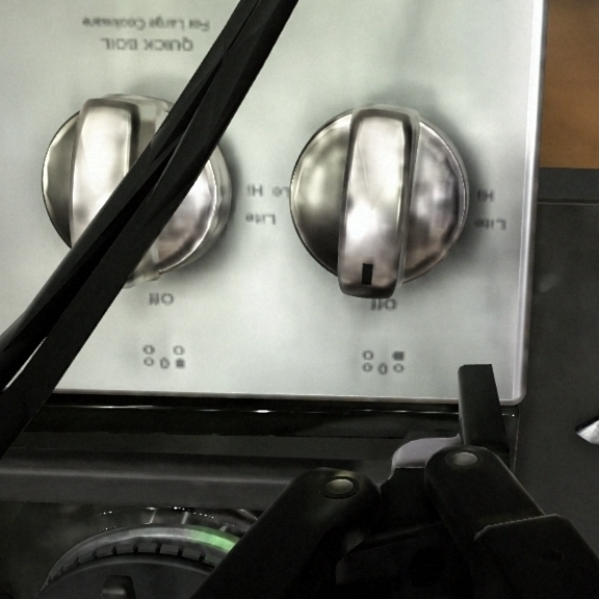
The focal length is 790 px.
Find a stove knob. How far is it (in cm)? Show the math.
Location: (379, 222)
Opposite edges: (328, 120), (429, 271)
Apparent size = √((429 - 328)² + (271 - 120)²) = 182 px
Real size ≈ 5.0 cm
Distance from the camera = focal length · real size / apparent size = 790 · 5.0 / 182 = 21.7 cm
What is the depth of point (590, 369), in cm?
34.4
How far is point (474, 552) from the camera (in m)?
0.10
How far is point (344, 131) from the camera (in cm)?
21.7
